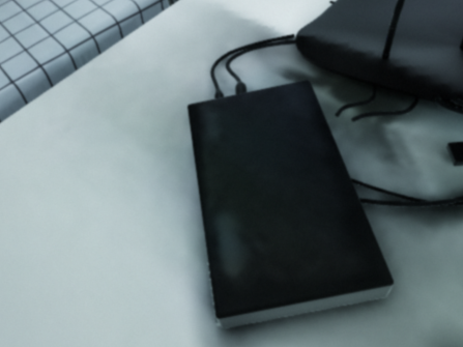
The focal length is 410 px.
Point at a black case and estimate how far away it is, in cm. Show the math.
Location: (285, 217)
Edges: (202, 216), (354, 187)
Size in the image = √((354 − 202)² + (216 − 187)²) = 155 px
Physical size ≈ 11.3 cm
Depth = focal length × physical size / size in the image = 410 × 11.3 / 155 = 29.9 cm
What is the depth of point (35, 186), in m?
0.38
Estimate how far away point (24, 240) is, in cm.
34.9
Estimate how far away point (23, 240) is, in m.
0.35
